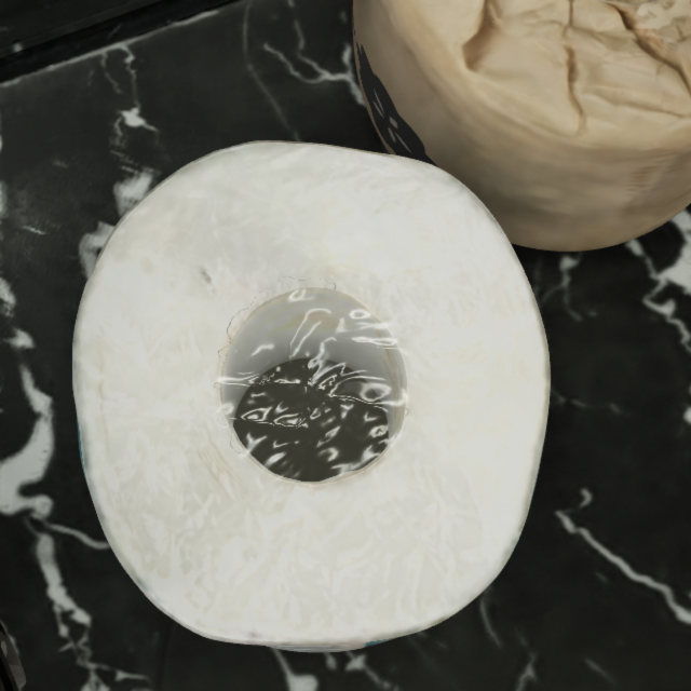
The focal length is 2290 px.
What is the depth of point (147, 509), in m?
0.484
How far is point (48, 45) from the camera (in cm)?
61.9
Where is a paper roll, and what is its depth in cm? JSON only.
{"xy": [249, 423], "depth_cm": 48.8}
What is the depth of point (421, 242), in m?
0.493
